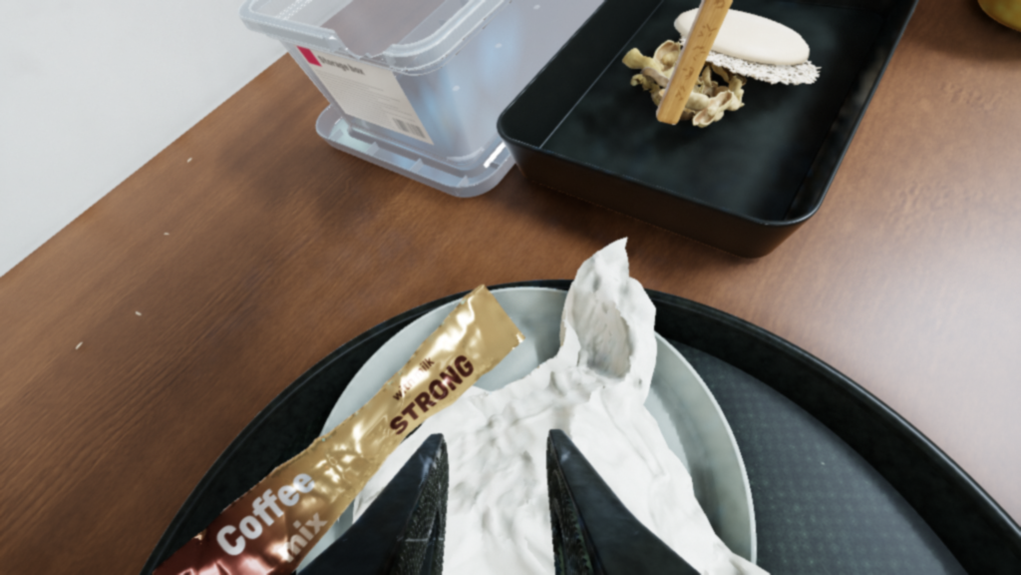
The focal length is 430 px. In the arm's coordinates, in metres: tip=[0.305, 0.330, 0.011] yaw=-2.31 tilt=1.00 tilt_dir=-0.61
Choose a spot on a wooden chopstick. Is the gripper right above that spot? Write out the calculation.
Wooden chopstick: pixel (670, 112)
Spot straight below the gripper: (540, 491)
Error right in the picture ≈ 0.059 m
Error up in the picture ≈ 0.098 m
Picture right, in the arm's axes = (cos(yaw), sin(yaw)) = (cos(-2.31), sin(-2.31)) = (-0.674, -0.739)
Picture up, in the arm's axes = (-sin(yaw), cos(yaw)) = (0.739, -0.674)
Move = error right * picture right + error up * picture up = 0.059 * (-0.674, -0.739) + 0.098 * (0.739, -0.674) = (0.033, -0.110) m
New position = tip + move = (0.305, 0.330) + (0.033, -0.110) = (0.338, 0.220) m
Length of the move = sqrt(0.033^2 + (-0.110)^2) = 0.115 m
Lined up (within 0.02 m)? 0.115 >= 0.02, so no
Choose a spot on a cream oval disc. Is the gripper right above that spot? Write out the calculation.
Cream oval disc: pixel (785, 50)
Spot straight below the gripper: (540, 491)
Error right in the picture ≈ 0.170 m
Error up in the picture ≈ 0.244 m
Picture right, in the arm's axes = (cos(yaw), sin(yaw)) = (cos(-2.31), sin(-2.31)) = (-0.674, -0.739)
Picture up, in the arm's axes = (-sin(yaw), cos(yaw)) = (0.739, -0.674)
Move = error right * picture right + error up * picture up = 0.170 * (-0.674, -0.739) + 0.244 * (0.739, -0.674) = (0.066, -0.290) m
New position = tip + move = (0.305, 0.330) + (0.066, -0.290) = (0.371, 0.040) m
Length of the move = sqrt(0.066^2 + (-0.290)^2) = 0.297 m
Lined up (within 0.02 m)? 0.297 >= 0.02, so no
